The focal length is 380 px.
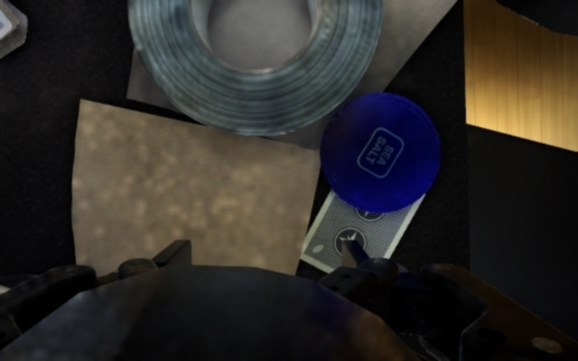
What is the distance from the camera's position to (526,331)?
82mm

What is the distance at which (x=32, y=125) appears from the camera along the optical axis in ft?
0.933

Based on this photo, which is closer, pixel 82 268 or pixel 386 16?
pixel 82 268

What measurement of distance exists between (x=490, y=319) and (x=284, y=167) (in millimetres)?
204

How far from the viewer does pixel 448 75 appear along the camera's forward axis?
0.908 ft

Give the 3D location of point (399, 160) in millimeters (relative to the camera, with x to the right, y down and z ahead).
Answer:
(79, -15, 275)

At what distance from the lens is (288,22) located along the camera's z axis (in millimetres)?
274

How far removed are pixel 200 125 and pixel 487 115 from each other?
94.0cm

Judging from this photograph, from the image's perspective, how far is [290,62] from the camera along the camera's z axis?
0.230m

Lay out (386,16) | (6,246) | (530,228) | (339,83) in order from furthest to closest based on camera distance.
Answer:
(530,228) → (6,246) → (386,16) → (339,83)

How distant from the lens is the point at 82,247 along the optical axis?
28.7 centimetres

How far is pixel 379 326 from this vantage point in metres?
0.048

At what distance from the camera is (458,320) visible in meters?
0.123

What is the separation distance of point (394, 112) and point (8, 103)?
28.2 centimetres

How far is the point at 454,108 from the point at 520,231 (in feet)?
1.257

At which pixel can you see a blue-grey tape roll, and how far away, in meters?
(192, 63), 0.231 meters

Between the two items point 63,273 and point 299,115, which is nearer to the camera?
point 63,273

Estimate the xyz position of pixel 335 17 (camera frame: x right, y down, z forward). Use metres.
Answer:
(0.028, -0.097, 0.228)

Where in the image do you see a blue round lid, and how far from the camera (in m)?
(399, 140), 0.274 m
